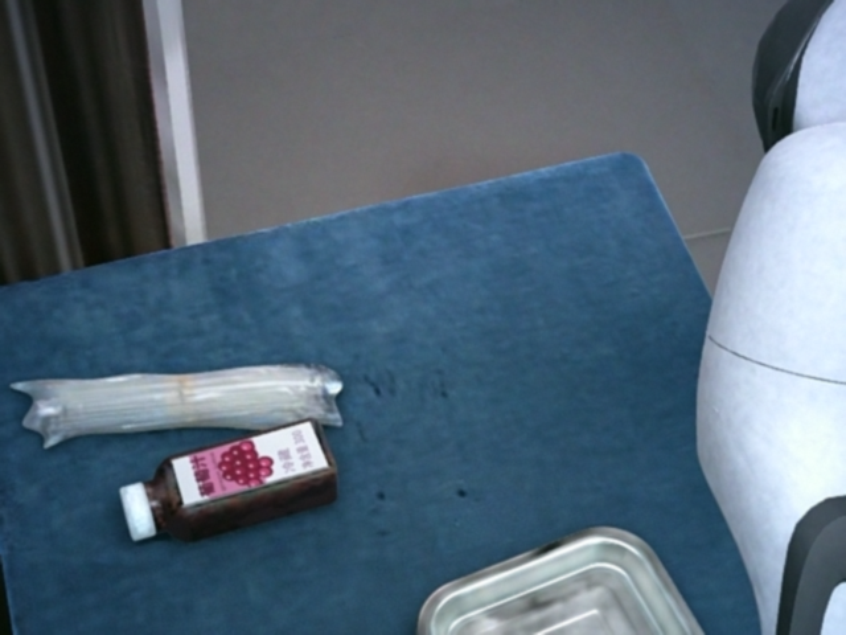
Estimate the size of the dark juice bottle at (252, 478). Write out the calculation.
Physical span ≈ 13.6 cm
Opposite edges: (150, 507), (333, 457)
Span in pixels = sqrt((333 - 150)^2 + (507 - 457)^2) = 190 px
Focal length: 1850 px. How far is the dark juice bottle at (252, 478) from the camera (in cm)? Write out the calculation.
Depth = focal length * physical span / span in pixels = 1850 * 13.6 / 190 = 132.4 cm
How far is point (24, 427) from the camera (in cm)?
141.4
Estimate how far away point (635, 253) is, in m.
1.53
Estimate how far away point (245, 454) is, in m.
1.34
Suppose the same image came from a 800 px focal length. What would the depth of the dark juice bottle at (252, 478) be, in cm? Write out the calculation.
Depth = focal length * physical span / span in pixels = 800 * 13.6 / 190 = 57.3 cm
